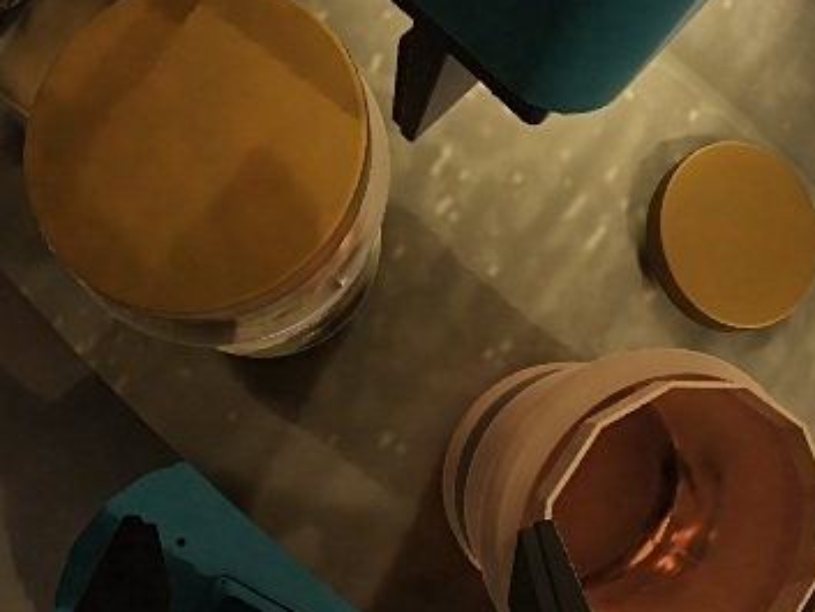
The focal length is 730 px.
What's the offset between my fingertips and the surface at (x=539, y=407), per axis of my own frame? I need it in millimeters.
right by 52 mm, up by 2 mm, forward by 58 mm

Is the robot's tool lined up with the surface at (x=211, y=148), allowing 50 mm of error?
no

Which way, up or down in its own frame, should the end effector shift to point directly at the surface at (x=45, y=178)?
up

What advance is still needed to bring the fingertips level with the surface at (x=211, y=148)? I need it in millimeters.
64 mm

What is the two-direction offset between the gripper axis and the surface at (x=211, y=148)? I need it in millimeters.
left by 32 mm, up by 72 mm

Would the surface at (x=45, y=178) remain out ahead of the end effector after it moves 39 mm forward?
yes

